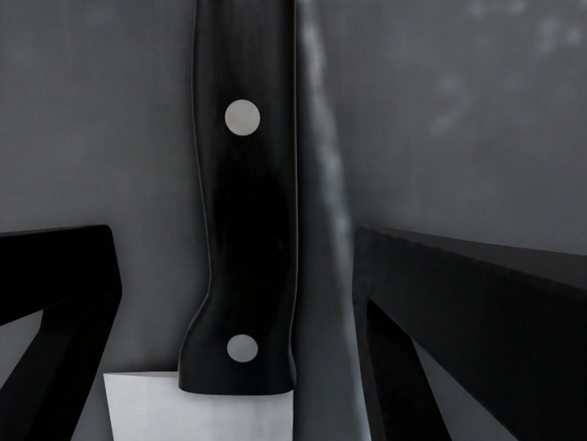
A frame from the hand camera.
### Does point <156, 297> appear on the left or right relative to the tool tip?
A) left B) right
A) left

### Robot, is point <208, 149> under 0.9cm from your finger tips?
A) Yes B) No
B) No

### Relative move from jaws to point <46, 42>?
A) right by 4.2cm, then up by 3.5cm, then forward by 3.1cm B) left by 4.2cm, then up by 3.5cm, then forward by 3.1cm C) left by 4.2cm, then down by 3.5cm, then forward by 3.1cm D) right by 4.2cm, then down by 3.5cm, then forward by 3.1cm
B) left by 4.2cm, then up by 3.5cm, then forward by 3.1cm

### What's the remaining forward stroke to point <156, 297>?
A) 1.9cm B) 7.6cm C) 3.8cm
A) 1.9cm

